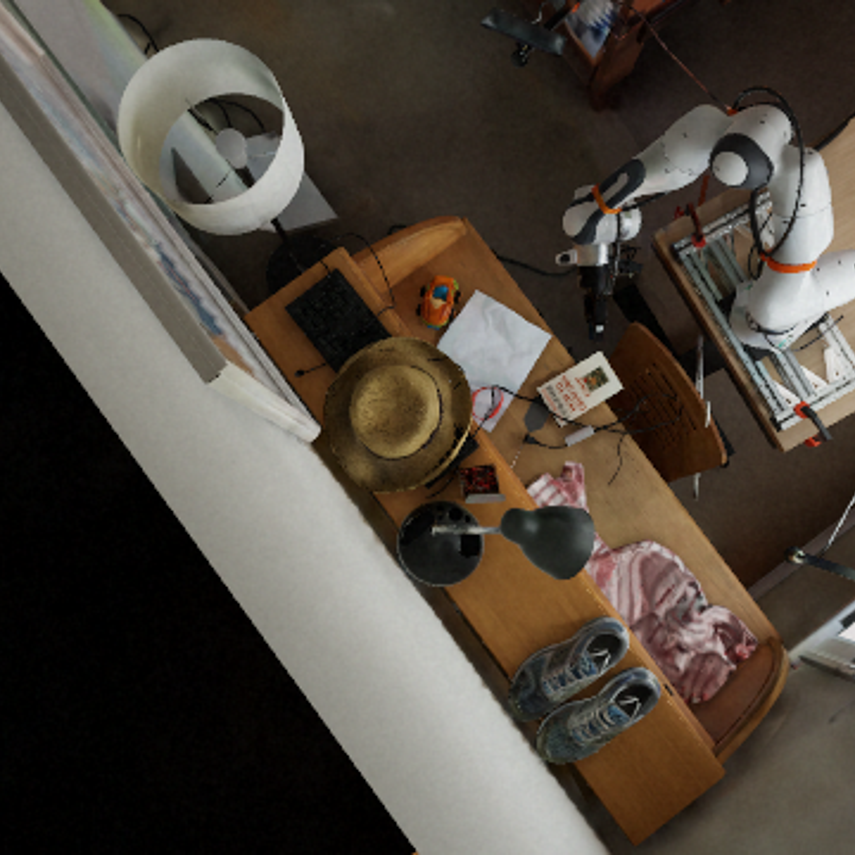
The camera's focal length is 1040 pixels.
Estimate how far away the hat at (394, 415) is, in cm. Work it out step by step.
True size ≈ 29.9 cm
Edge pixels: (342, 468), (450, 360)
Size in the image = √((450 - 342)² + (468 - 360)²) = 153 px
Distance = focal length · true size / size in the image = 1040 · 29.9 / 153 = 203.2 cm
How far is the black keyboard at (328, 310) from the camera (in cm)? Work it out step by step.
True size ≈ 15.9 cm
Edge pixels: (310, 287), (360, 351)
Size in the image = √((360 - 310)² + (351 - 287)²) = 81 px
Distance = focal length · true size / size in the image = 1040 · 15.9 / 81 = 204.1 cm
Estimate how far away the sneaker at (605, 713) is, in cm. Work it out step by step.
True size ≈ 26.0 cm
Edge pixels: (537, 752), (659, 683)
Size in the image = √((659 - 537)² + (752 - 683)²) = 140 px
Distance = focal length · true size / size in the image = 1040 · 26.0 / 140 = 193.1 cm
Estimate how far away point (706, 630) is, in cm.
239.5
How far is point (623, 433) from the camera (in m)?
2.443
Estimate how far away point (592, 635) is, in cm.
191.2
